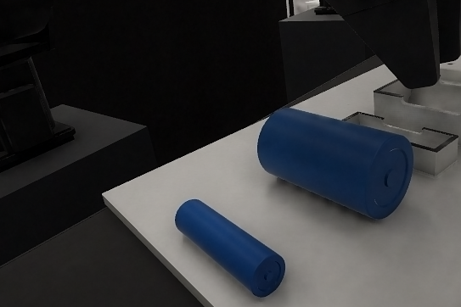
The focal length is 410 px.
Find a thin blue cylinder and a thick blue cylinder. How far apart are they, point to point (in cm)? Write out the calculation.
Thin blue cylinder: pixel (208, 223), depth ≈ 15.1 cm
Thick blue cylinder: pixel (344, 169), depth ≈ 15.2 cm
Gap in the image plane ≈ 5.4 cm
Depth gap = 15.2 - 15.1 = 0.1 cm
Distance = √(gap in the image plane² + depth gap²) = √(5.4² + 0.1²) = 5.4 cm
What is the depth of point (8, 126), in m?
0.27
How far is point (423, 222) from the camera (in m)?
0.15
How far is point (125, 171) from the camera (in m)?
0.31
